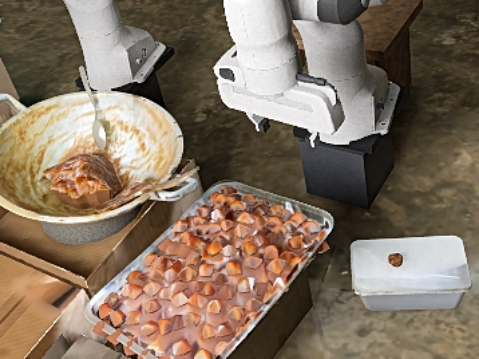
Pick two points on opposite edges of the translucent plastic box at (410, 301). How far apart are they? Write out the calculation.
Physical span ≈ 16.3 cm
Edge pixels: (364, 303), (461, 300)
Span in the image = √((461 − 364)² + (303 − 300)²) = 97 px
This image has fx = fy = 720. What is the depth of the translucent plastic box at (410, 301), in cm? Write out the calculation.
Distance = focal length × physical span ÷ span in the image = 720 × 16.3 ÷ 97 = 121.0 cm
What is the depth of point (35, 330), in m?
1.149
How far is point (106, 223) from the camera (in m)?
1.354
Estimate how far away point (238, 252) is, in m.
1.134
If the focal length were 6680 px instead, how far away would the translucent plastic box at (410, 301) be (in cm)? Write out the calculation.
Distance = focal length × physical span ÷ span in the image = 6680 × 16.3 ÷ 97 = 1122.5 cm
